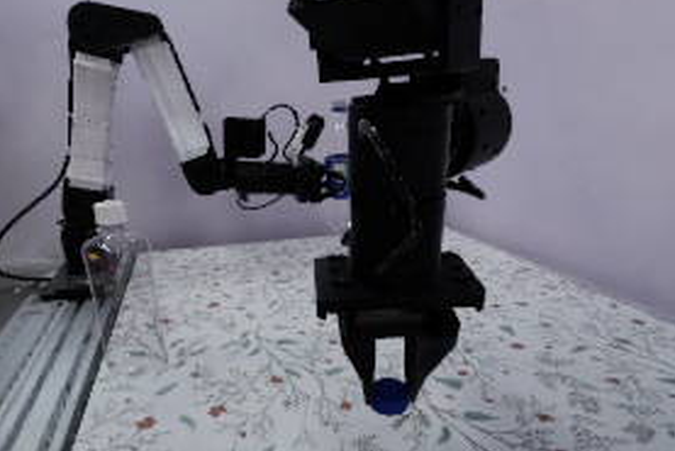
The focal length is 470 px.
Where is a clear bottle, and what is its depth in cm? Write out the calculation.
Pixel: (123, 308)
Endpoints: (112, 224), (135, 375)
Apparent size = √((135 - 112)² + (375 - 224)²) = 153 px
Physical size ≈ 16.1 cm
Distance from the camera = focal length · physical size / apparent size = 470 · 16.1 / 153 = 49.5 cm
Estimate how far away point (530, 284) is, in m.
0.766
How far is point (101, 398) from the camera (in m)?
0.469
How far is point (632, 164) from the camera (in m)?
0.677
